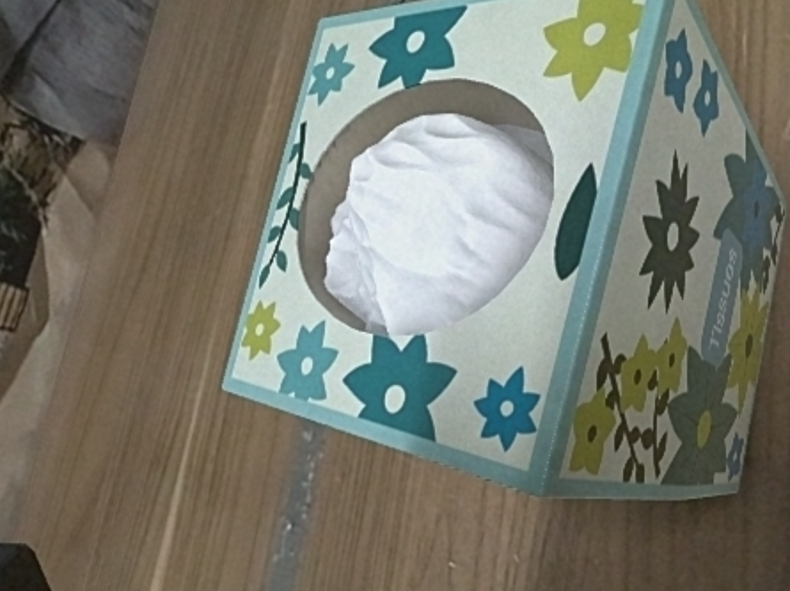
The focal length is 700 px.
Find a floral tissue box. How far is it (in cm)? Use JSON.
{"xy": [565, 384], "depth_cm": 13.3}
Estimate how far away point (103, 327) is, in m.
0.481
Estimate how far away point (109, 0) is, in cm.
53.3
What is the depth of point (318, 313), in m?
0.179
